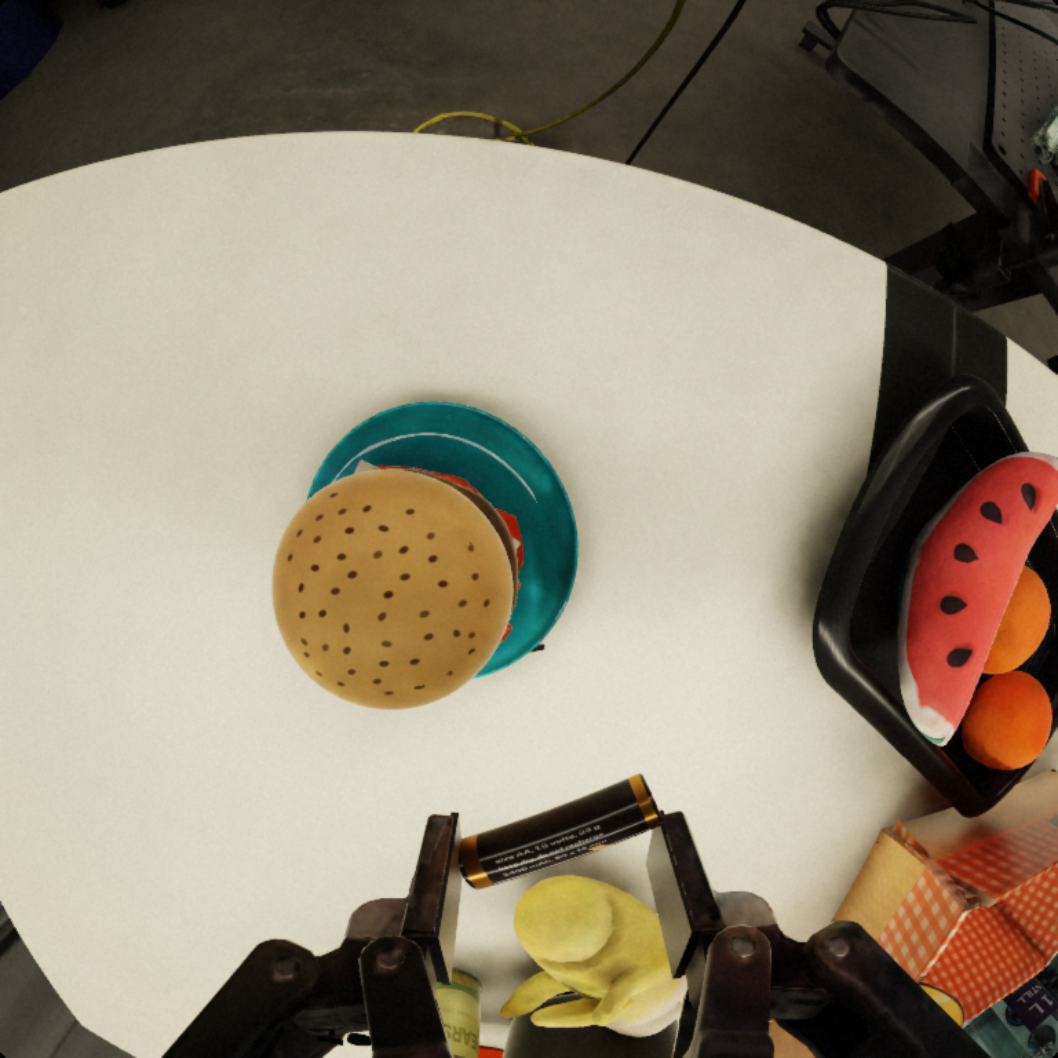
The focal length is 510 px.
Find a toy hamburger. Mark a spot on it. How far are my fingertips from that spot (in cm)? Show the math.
Where the fingertips would meet: at (557, 833), depth: about 11.4 cm
Toy hamburger: at (440, 562), depth: about 11.9 cm
Ahead = object depth - fingertip depth = 11.9 - 11.4 = 0.5 cm
Right of the fingertips: about -2.8 cm
Down from the fingertips: about -6.9 cm
Straight-line distance = sqrt(ahead^2 + right^2 + down^2) = sqrt(0.5^2 + (-2.8)^2 + (-6.9)^2) = 7.5 cm
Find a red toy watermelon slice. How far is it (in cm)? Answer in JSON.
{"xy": [951, 594], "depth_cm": 15.0}
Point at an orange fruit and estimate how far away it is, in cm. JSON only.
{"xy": [1015, 739], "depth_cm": 16.5}
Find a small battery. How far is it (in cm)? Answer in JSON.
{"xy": [544, 850], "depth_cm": 10.1}
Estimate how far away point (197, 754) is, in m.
0.194
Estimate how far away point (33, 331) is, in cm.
16.5
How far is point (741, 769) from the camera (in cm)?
20.3
